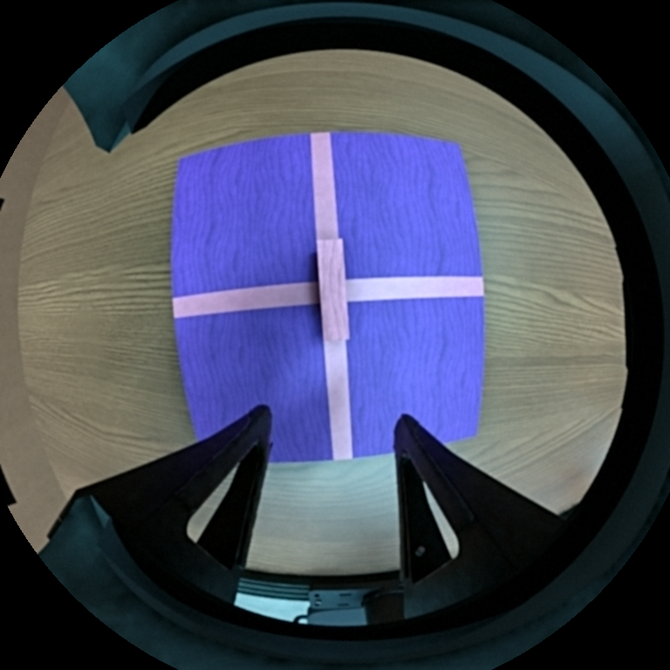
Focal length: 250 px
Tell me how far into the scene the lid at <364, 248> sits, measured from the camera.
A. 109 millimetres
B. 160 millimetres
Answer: B
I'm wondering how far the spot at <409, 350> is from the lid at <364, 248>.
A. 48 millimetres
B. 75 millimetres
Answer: B
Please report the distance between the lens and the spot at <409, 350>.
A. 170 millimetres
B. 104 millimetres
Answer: A
